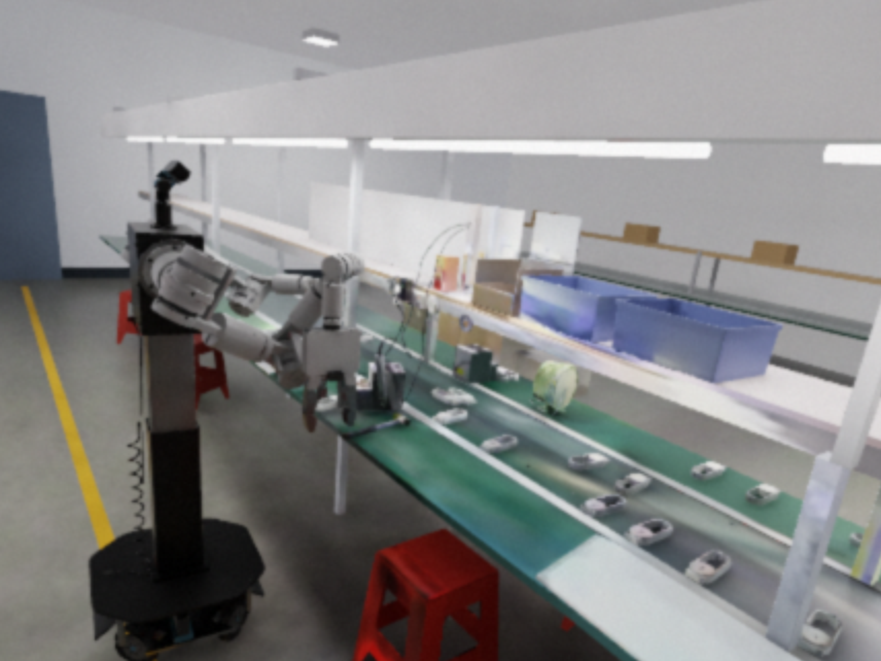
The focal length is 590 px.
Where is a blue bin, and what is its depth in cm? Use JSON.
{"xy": [702, 330], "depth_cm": 138.0}
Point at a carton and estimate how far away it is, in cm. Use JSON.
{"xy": [495, 293], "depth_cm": 193.7}
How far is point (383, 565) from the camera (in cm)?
188.2
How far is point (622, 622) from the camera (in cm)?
125.6
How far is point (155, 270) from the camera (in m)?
1.506
